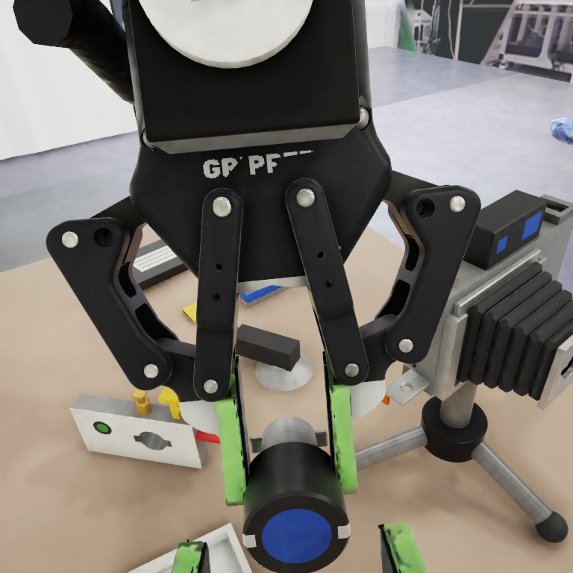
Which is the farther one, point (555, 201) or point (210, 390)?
point (555, 201)

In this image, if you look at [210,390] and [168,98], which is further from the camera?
[210,390]

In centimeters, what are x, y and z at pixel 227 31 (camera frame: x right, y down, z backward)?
(-1.2, -5.4, -10.9)

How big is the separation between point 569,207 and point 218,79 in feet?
1.00

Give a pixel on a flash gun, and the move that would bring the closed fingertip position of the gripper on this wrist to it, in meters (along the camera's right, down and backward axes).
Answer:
[278, 354], offset (-0.010, -0.016, -0.338)

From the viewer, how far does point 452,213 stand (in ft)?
0.53

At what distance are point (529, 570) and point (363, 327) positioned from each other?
27.5cm

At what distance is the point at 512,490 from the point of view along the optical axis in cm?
36.7

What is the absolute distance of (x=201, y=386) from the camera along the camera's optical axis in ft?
0.55

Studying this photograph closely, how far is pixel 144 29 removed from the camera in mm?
116

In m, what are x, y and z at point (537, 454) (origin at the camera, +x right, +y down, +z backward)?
(0.203, 0.136, -0.420)

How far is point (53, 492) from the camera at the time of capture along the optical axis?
1.364 ft

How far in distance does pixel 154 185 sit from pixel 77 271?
35mm

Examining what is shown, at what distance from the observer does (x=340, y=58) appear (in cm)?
11.8

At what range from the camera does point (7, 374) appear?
1.738 ft

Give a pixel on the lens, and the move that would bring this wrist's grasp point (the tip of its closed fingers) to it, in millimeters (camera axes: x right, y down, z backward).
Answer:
[280,512], offset (-4, -11, -10)

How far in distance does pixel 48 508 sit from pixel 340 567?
0.23 metres

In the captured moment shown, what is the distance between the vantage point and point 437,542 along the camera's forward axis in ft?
1.20

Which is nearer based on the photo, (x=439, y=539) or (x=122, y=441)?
(x=439, y=539)
